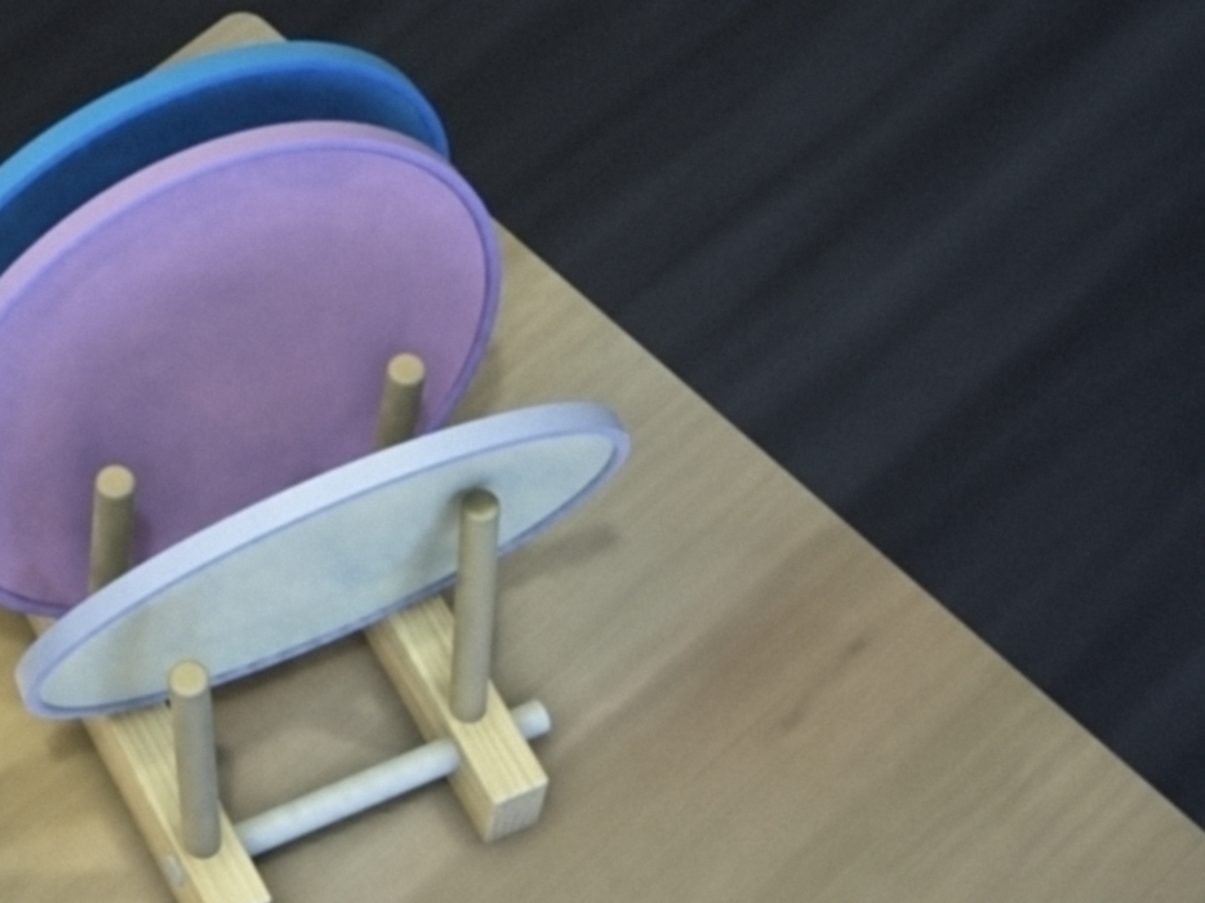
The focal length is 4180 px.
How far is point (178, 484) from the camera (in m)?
0.789
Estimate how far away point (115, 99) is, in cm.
72.9
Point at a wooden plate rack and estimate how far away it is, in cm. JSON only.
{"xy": [169, 759], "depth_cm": 78.8}
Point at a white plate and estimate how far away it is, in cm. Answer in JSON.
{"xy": [261, 577], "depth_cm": 74.9}
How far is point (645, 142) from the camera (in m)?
2.021
